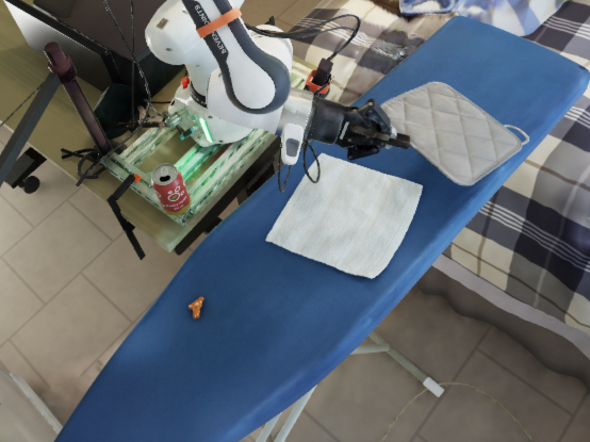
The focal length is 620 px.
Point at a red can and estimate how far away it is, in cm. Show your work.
Position in the image: (171, 191)
Edge pixels: (156, 196), (185, 183)
Span in pixels = √((185 − 156)² + (196 − 183)²) = 32 px
True span ≈ 6.4 cm
Depth = focal length × true span ÷ span in pixels = 620 × 6.4 ÷ 32 = 124.0 cm
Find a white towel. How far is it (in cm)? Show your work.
Position in the image: (338, 214)
Edge pixels: (292, 194), (403, 236)
Span in pixels = √((403 − 292)² + (236 − 194)²) = 119 px
True span ≈ 23.0 cm
Depth = focal length × true span ÷ span in pixels = 620 × 23.0 ÷ 119 = 119.8 cm
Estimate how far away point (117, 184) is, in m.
1.456
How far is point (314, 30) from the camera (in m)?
1.797
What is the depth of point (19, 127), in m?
1.167
